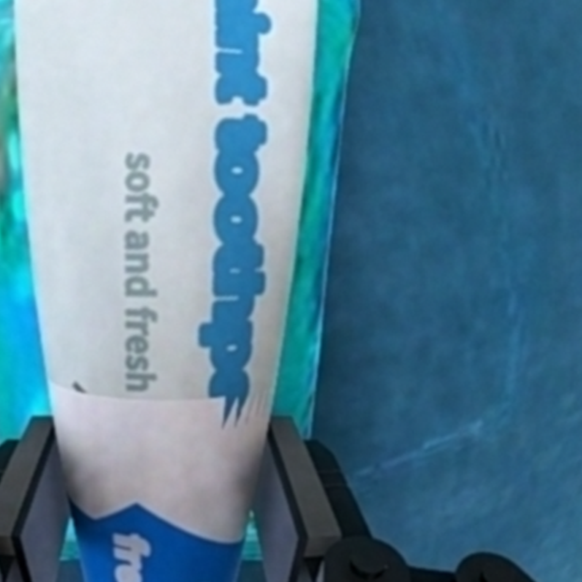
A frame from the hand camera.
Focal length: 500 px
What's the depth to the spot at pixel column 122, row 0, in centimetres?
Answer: 6.6 cm
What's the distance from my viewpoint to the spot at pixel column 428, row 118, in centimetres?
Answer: 15.5 cm
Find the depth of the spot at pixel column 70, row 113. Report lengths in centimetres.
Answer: 6.6 cm
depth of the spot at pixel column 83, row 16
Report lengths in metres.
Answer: 0.065 m
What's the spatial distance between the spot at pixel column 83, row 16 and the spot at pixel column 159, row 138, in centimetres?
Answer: 2.4 cm
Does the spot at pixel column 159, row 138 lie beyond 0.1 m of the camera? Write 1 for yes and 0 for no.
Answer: 0
